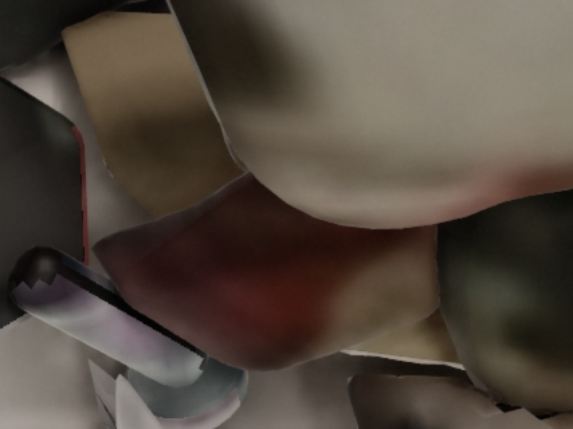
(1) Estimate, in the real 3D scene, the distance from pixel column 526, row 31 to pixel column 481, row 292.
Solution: ~6.4 centimeters.
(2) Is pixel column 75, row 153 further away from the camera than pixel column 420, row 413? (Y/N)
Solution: Y.
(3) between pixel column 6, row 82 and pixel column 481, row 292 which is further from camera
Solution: Pixel column 6, row 82.
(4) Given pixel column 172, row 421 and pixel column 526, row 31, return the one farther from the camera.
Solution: Pixel column 172, row 421.
